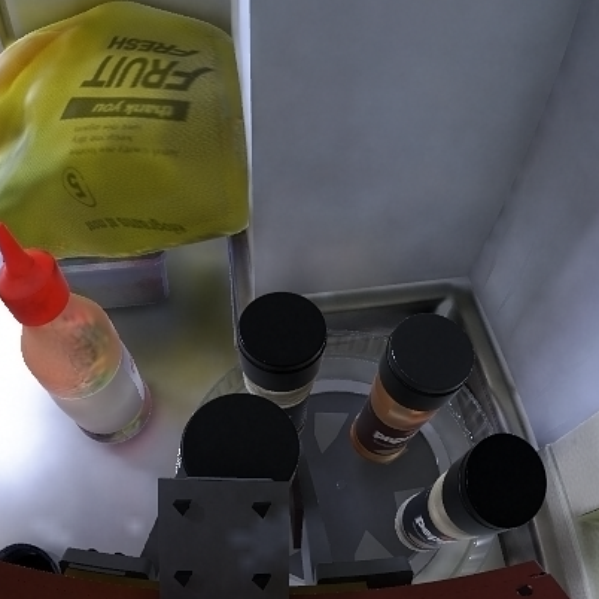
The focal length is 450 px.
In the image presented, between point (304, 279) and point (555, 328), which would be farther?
point (304, 279)

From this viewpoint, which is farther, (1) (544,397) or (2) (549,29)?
(1) (544,397)

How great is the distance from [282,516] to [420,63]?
192 mm

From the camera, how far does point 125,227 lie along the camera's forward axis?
0.841 feet

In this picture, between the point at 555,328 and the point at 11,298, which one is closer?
the point at 11,298

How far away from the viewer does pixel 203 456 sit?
14.5cm

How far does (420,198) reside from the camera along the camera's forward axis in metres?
0.259

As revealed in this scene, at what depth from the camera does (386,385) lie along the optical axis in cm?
20.2

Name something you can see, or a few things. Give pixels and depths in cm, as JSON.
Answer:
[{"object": "red capped sauce bottle", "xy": [106, 373], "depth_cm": 22.3}, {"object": "small orange spice jar", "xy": [426, 359], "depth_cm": 19.0}, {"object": "yellow plastic bag", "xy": [67, 160], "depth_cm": 20.9}]

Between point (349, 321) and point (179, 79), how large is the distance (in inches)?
7.68

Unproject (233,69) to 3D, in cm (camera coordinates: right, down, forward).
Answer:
(-4.0, -14.3, 25.4)

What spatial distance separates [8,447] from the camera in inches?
10.57

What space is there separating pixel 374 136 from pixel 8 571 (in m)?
0.231

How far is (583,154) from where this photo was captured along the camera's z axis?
0.193m

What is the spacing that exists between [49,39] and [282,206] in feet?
0.626

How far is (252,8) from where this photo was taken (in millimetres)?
153

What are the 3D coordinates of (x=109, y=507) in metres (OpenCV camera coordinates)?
(-0.121, 0.137, 0.256)

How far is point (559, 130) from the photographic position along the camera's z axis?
0.678 ft
